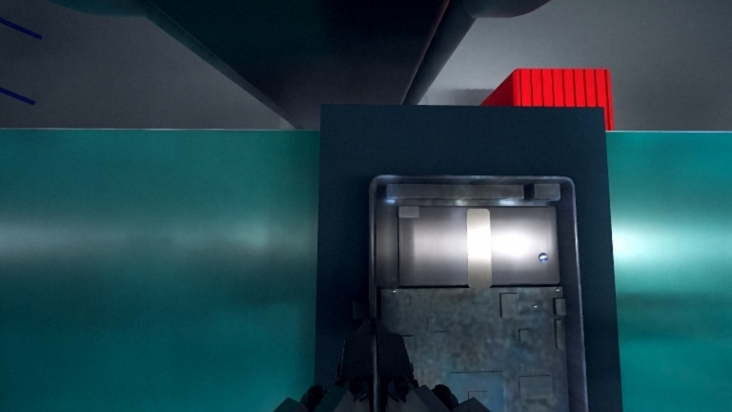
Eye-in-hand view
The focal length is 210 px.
[request] Compute the depth of the spot at (279, 70) in camera coordinates. Measure in millimetres.
[reply] 168
[request] I'm trying to tell which is farther from the camera, the spot at (602, 161) or the spot at (111, 340).
[reply] spot at (111, 340)
[request] Could you work out the distance between the spot at (460, 257) and the spot at (279, 70) in millimetres?
[reply] 195
[request] Next: the spot at (287, 329) or the spot at (582, 178), which is closer to the camera?
[reply] spot at (582, 178)
[request] Find the depth of the spot at (328, 2). Measure in millimetres.
[reply] 104
[request] Estimate the distance between the camera and the spot at (460, 257). Measure in millimetres.
[reply] 145
[request] Quick check: how far is the spot at (328, 2) from the spot at (582, 178) in millimetres?
[reply] 206
